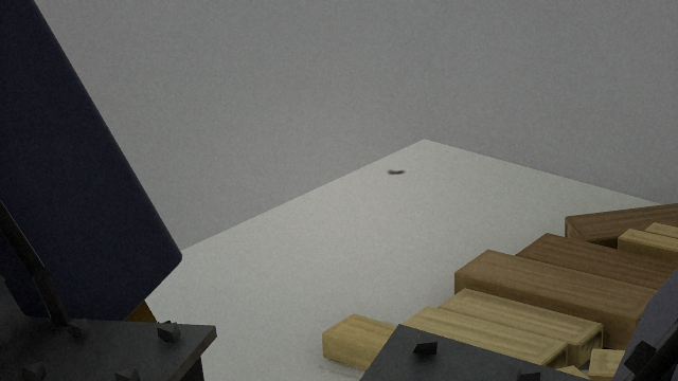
camera-to-spot at pixel <627, 240> distance - 66.2 cm.
camera-to-spot at pixel <11, 47> distance - 36.0 cm.
camera-to-spot at pixel <41, 196> distance - 35.1 cm.
camera-to-spot at pixel <461, 309> distance - 63.4 cm.
camera-to-spot at pixel <40, 276> distance - 32.7 cm.
camera-to-spot at pixel <655, 271> distance - 64.7 cm.
